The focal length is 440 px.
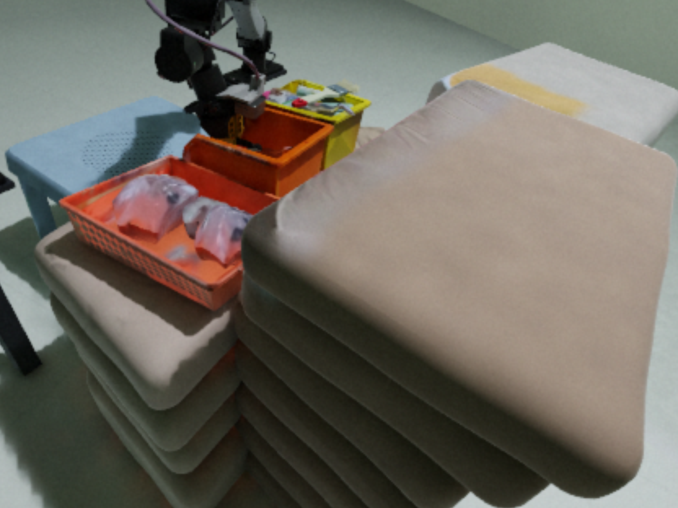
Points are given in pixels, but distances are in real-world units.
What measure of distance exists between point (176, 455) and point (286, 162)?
0.495 meters

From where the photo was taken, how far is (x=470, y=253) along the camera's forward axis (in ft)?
1.398

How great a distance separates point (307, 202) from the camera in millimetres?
439

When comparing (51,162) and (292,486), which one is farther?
(51,162)

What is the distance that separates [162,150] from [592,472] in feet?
3.558

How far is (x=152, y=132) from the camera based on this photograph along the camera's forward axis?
1146 mm

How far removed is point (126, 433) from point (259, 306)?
0.535 meters

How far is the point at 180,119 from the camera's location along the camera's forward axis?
1216mm

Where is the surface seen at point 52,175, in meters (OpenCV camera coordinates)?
(-0.641, -0.178, 0.960)

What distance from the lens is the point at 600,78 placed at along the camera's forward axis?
1051 millimetres

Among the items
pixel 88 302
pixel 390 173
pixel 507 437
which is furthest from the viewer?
pixel 88 302

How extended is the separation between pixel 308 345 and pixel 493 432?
20.4 centimetres

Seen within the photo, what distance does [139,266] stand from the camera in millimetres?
630

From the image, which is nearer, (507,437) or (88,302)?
(507,437)

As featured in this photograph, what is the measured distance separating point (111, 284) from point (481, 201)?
514 millimetres

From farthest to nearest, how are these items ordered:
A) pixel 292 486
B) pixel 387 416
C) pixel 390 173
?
pixel 292 486, pixel 390 173, pixel 387 416

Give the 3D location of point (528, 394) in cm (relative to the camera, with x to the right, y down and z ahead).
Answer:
(14.0, 10.4, 33.1)

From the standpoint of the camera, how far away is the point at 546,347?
0.357 meters

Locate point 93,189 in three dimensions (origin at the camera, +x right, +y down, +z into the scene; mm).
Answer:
(-370, -98, 649)

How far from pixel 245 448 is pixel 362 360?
1.781 ft

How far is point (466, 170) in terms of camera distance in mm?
541

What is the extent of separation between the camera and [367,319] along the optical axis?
0.372 metres

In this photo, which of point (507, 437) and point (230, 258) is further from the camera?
point (230, 258)
